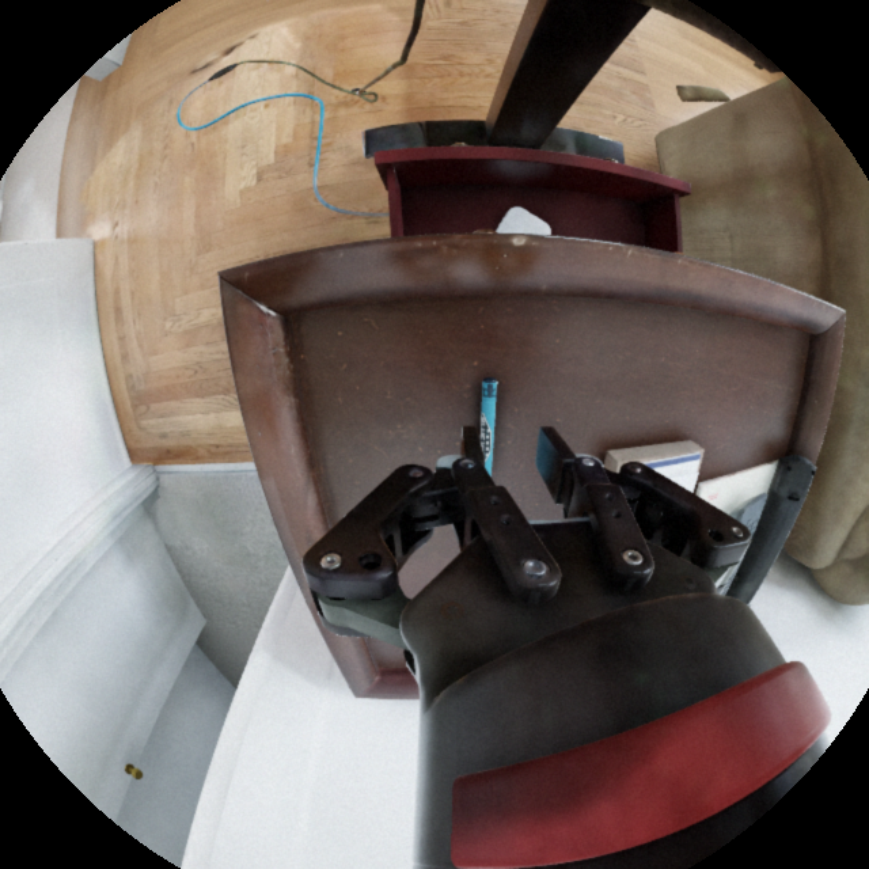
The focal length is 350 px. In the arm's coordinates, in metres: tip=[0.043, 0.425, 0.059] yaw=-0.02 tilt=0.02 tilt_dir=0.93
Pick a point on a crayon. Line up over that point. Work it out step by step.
Crayon: at (489, 416)
Going straight down, the gripper lands at: (493, 416)
Offset right in the image ≈ -0.003 m
Offset up in the image ≈ 0.001 m
Image right, in the arm's axes = (cos(yaw), sin(yaw)) = (cos(-0.02), sin(-0.02)) = (1.000, -0.020)
Image up, in the arm's axes = (-sin(yaw), cos(yaw)) = (0.020, 1.000)
Move = offset right × image right + offset up × image up = -0.003 × (1.000, -0.020) + 0.001 × (0.020, 1.000) = (-0.003, 0.001) m
New position = tip + move = (0.043, 0.425) + (-0.003, 0.001) = (0.040, 0.426) m
Length of the move = √((-0.003)² + 0.001²) = 0.003 m
Lined up already (within 0.02 m)? 0.003 < 0.02, so yes
